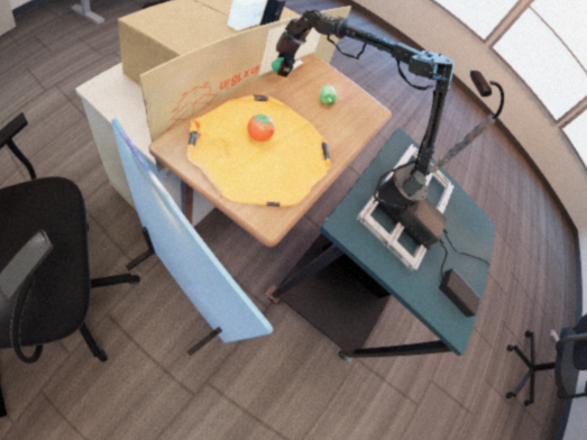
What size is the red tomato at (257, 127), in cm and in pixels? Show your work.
Real span ~ 6.0 cm
Endpoints: (246, 127), (274, 127)
Apparent span = 274 - 246 = 28 px
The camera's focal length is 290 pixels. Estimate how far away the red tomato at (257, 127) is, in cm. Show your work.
Distance from the camera = focal length * real span / apparent span = 290 * 6.0 / 28 = 62.1 cm
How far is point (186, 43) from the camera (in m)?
0.562
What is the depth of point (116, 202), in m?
1.228
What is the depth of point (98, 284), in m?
0.980
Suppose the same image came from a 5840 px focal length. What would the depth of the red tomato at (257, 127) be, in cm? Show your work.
Distance from the camera = focal length * real span / apparent span = 5840 * 6.0 / 28 = 1251.4 cm
